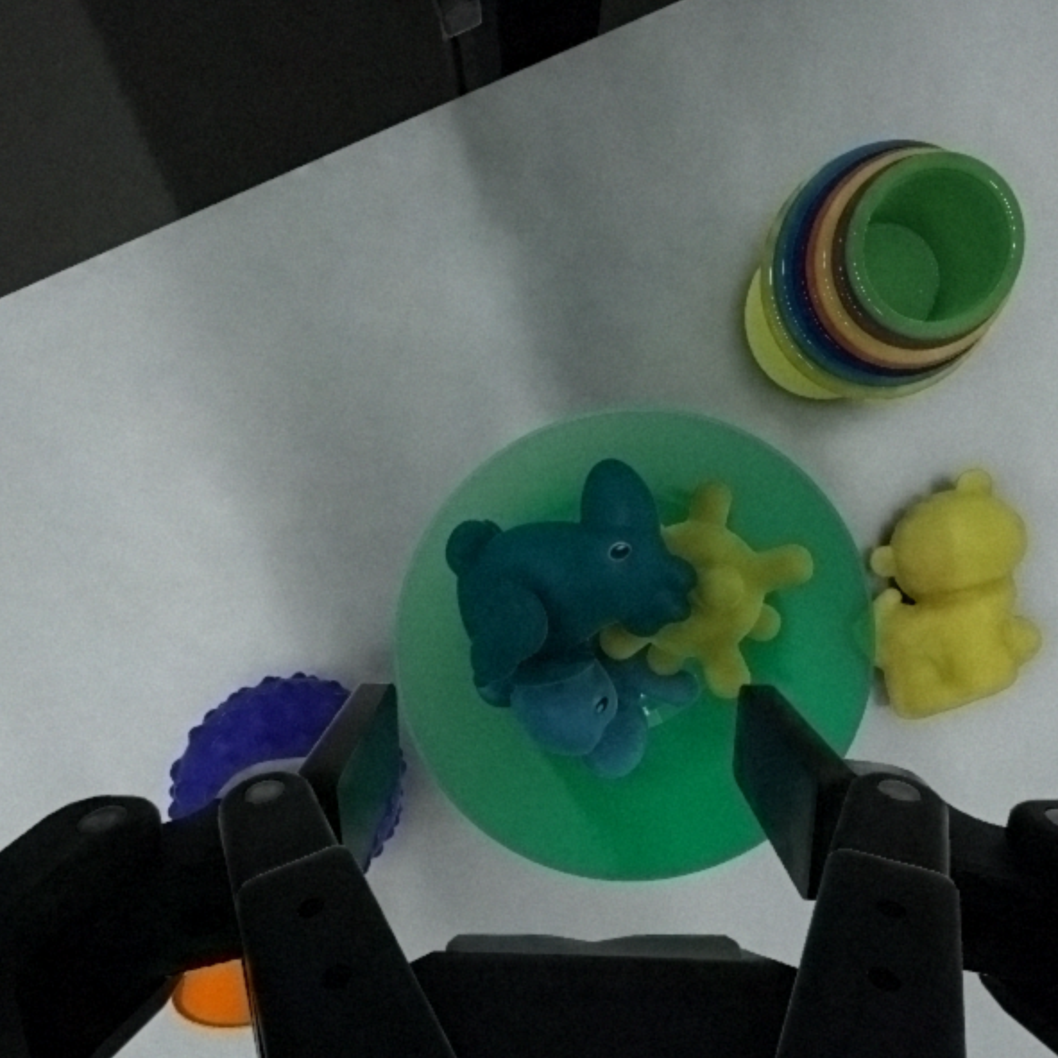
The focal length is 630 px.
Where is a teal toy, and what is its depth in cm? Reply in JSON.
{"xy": [618, 571], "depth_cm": 18.1}
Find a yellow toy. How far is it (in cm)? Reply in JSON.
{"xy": [951, 541], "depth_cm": 24.1}
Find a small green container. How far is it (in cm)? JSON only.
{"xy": [926, 267], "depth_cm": 22.3}
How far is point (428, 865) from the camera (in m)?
0.29
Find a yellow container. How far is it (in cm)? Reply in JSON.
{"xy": [797, 380], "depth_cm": 25.0}
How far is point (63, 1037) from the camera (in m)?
0.07
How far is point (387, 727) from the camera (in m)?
0.12
